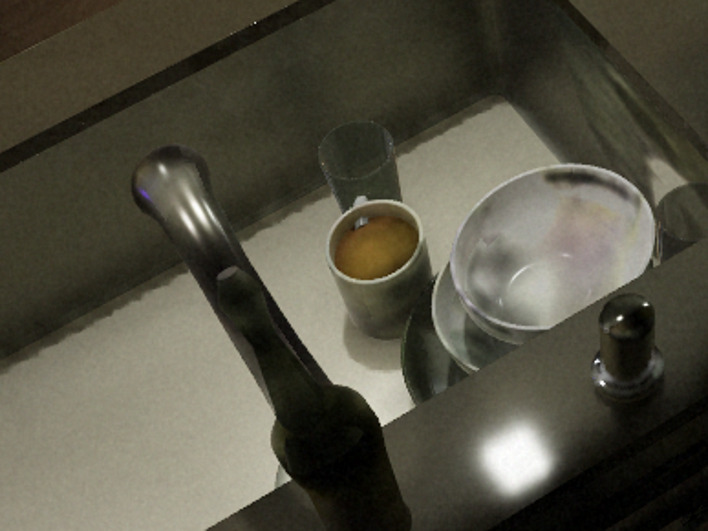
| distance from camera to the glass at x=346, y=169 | 45.1 inches |
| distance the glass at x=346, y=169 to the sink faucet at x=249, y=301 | 21.8 inches |
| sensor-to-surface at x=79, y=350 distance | 45.2 inches |
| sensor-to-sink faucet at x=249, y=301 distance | 23.8 inches |
